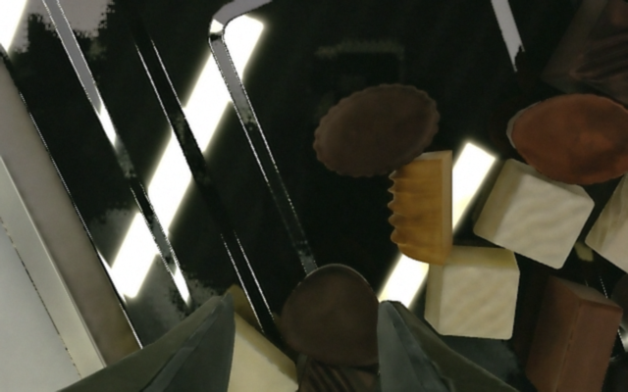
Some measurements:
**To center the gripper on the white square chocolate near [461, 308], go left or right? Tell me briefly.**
Right for the white square chocolate near [461, 308].

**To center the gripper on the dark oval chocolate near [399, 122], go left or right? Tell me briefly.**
Right for the dark oval chocolate near [399, 122].

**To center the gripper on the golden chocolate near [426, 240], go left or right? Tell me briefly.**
Right for the golden chocolate near [426, 240].

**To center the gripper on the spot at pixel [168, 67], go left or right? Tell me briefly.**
Left for the spot at pixel [168, 67].

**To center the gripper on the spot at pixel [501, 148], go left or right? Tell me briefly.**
Right for the spot at pixel [501, 148].

